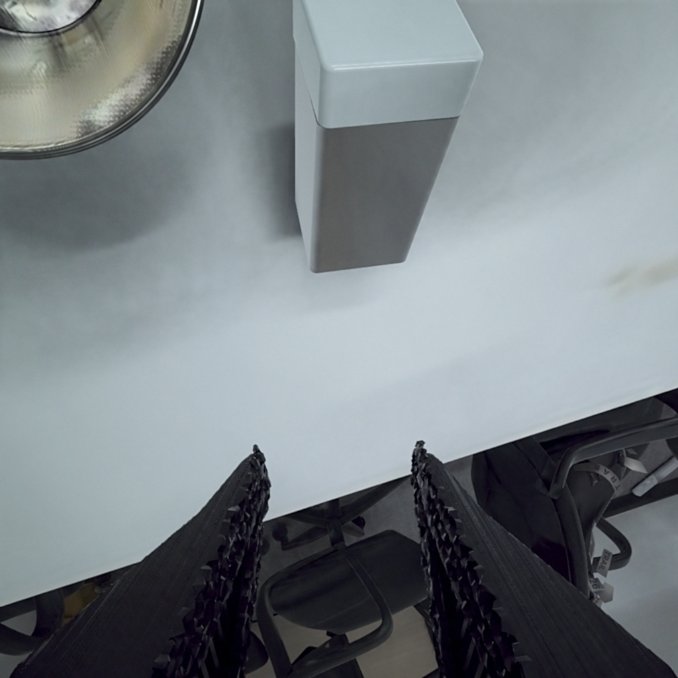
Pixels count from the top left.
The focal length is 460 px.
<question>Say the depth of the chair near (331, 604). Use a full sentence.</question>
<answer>In camera coordinates, the chair near (331, 604) has a depth of 141.4cm.</answer>
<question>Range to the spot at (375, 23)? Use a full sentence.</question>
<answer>The camera is separated from the spot at (375, 23) by 16.5cm.</answer>
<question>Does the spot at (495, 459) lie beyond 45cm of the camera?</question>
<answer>yep</answer>
